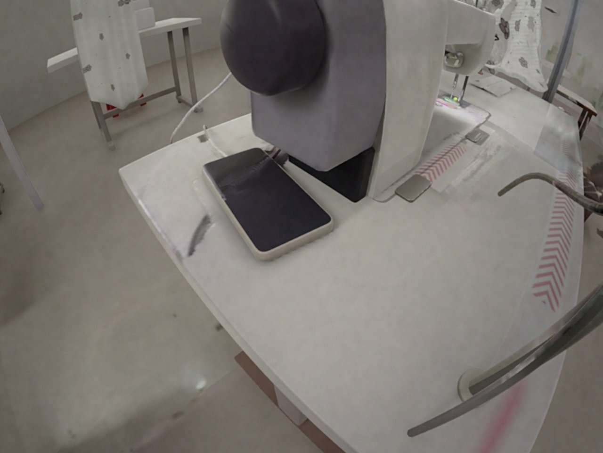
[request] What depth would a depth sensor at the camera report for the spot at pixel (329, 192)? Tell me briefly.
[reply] The distance from the camera to the spot at pixel (329, 192) is 32.0 cm.
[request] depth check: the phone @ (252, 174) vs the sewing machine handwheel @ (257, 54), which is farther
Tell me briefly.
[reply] For the phone @ (252, 174) versus the sewing machine handwheel @ (257, 54), the deeper object is the phone.
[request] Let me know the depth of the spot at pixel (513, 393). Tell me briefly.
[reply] The distance between the lens and the spot at pixel (513, 393) is 16.5 cm.
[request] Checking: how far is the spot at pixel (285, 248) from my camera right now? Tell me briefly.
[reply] Relative to the camera, the spot at pixel (285, 248) sits at a depth of 25.4 cm.
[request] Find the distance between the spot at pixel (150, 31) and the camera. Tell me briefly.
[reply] The distance from the camera to the spot at pixel (150, 31) is 148.5 cm.
